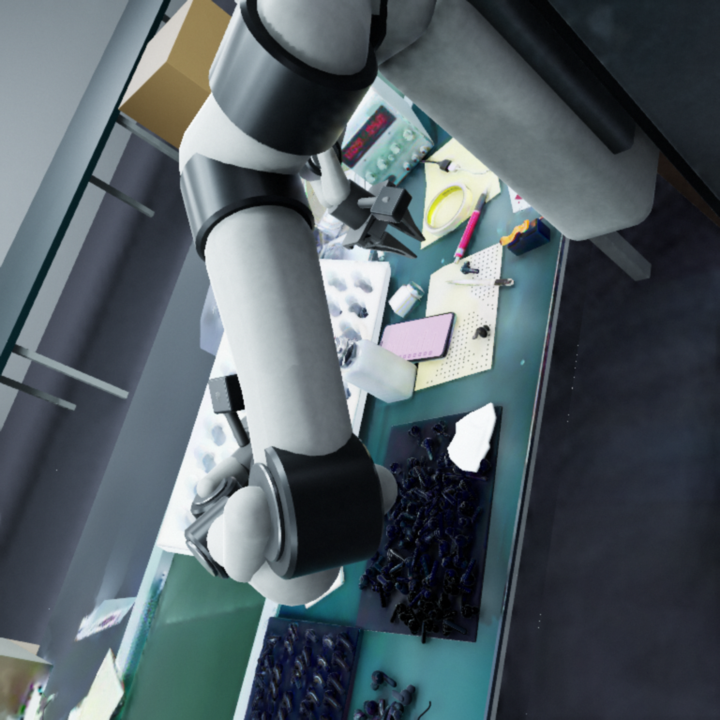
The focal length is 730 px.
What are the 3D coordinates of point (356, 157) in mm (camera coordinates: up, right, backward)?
(363, -6, -1305)

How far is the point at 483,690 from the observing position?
0.787 meters

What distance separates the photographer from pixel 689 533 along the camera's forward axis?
1.448 m

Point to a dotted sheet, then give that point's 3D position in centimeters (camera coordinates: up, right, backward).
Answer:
[454,298], at (9.3, 14.3, -110.3)

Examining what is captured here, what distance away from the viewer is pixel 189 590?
1338 millimetres

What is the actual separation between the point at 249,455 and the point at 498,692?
0.381 m

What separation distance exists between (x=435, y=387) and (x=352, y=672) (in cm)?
39.9

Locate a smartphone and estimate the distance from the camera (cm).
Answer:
(427,342), 109.2 cm

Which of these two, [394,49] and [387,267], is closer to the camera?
[394,49]

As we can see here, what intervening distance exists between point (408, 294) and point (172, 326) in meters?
0.993

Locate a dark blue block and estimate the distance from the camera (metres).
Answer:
(529, 234), 0.995 metres

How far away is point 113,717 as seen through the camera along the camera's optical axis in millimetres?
1323

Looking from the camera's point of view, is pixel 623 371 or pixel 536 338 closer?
pixel 536 338

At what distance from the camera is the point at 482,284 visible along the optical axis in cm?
106.1

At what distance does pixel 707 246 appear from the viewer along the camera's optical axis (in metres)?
1.697

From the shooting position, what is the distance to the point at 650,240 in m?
1.830

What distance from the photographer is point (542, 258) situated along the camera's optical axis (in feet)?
3.283

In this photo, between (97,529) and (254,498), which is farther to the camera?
(97,529)

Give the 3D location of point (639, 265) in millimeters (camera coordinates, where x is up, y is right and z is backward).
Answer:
(228, 676, -1755)

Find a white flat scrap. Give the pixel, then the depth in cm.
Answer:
(463, 446), 93.2 cm

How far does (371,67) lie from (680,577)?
1297mm
